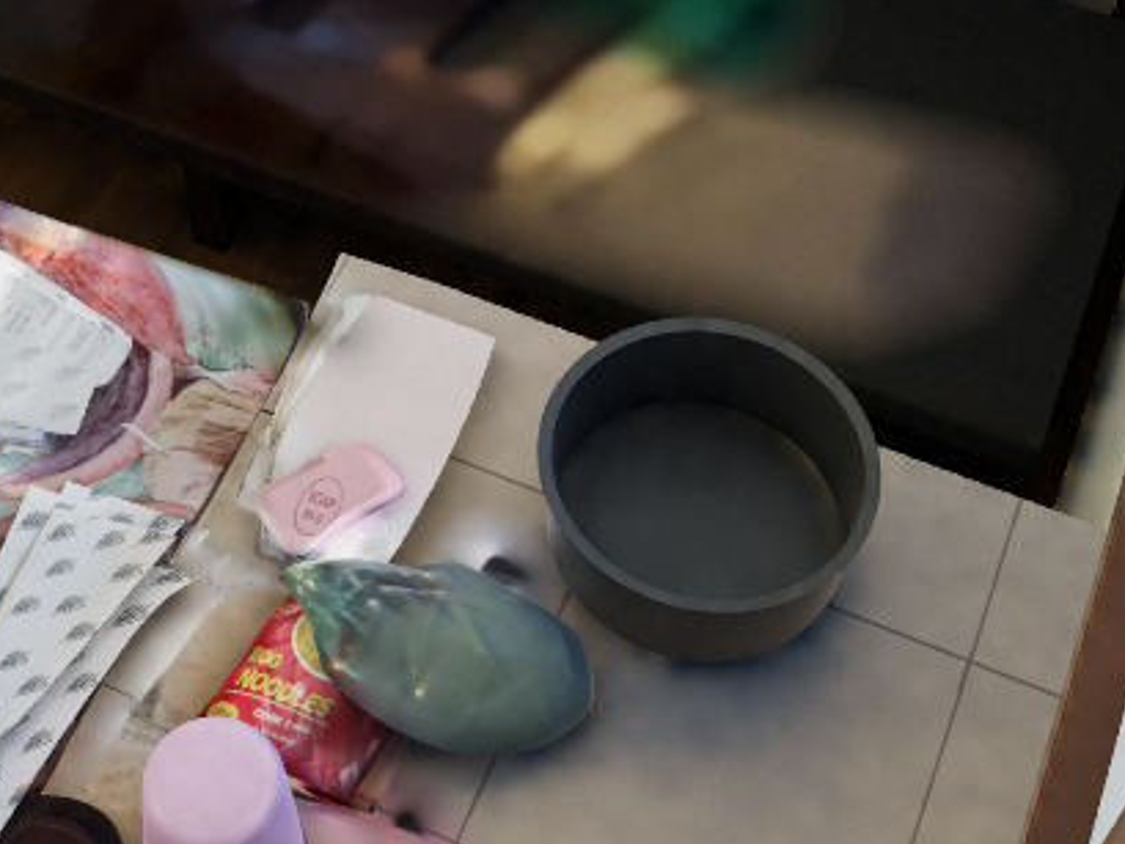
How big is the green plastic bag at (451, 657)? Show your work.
Physical size ≈ 25.0 cm
Edges: (280, 572), (577, 720)
Size in the image = √((577 - 280)² + (720 - 572)²) = 332 px
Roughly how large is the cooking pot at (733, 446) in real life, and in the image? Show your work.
Physical size ≈ 26.9 cm
Edges: (610, 629), (785, 338)
Size in the image = √((785 - 610)² + (629 - 338)²) = 340 px
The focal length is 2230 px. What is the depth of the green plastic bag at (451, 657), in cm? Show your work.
Depth = focal length × physical size / size in the image = 2230 × 25.0 / 332 = 167.9 cm
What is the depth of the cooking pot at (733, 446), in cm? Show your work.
Depth = focal length × physical size / size in the image = 2230 × 26.9 / 340 = 176.4 cm
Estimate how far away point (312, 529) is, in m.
1.768
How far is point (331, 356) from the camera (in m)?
1.887
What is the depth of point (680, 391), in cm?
184.9
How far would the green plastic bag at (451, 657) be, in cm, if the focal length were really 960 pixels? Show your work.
Depth = focal length × physical size / size in the image = 960 × 25.0 / 332 = 72.3 cm
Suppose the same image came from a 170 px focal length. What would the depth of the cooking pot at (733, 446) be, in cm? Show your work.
Depth = focal length × physical size / size in the image = 170 × 26.9 / 340 = 13.4 cm
